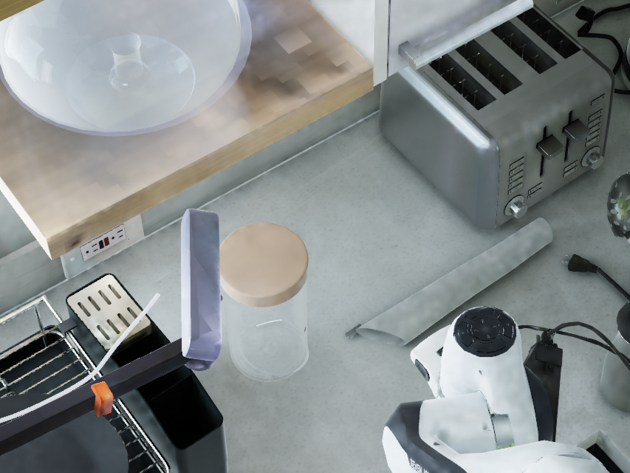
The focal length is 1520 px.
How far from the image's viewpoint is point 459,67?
2173 mm

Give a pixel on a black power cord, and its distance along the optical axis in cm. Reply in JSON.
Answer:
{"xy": [577, 264], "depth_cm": 217.6}

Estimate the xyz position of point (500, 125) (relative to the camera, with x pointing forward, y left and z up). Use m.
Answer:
(2.100, -0.256, 0.154)

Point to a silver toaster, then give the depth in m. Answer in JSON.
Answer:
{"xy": [499, 100], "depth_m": 2.128}

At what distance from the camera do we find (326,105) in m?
1.711

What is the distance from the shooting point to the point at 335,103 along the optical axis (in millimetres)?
1719

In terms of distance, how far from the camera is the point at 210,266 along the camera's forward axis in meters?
1.502

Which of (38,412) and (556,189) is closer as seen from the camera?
(38,412)

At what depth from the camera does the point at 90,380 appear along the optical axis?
2.014m

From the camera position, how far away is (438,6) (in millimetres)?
1719

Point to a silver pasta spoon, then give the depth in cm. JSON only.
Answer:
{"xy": [627, 187], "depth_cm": 192.2}

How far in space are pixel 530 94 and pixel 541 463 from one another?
845 millimetres

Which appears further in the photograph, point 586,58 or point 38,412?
point 586,58

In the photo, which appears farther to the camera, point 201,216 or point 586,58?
point 586,58

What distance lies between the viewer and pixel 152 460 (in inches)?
75.76

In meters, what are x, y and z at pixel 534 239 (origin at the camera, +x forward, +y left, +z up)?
(2.177, -0.314, -0.005)

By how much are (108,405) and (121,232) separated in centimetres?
66.8

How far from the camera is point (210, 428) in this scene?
6.293 feet

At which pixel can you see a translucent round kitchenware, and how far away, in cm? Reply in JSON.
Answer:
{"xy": [245, 18], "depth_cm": 165.7}

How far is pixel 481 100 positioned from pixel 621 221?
0.324m

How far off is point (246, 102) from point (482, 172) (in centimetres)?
54.2
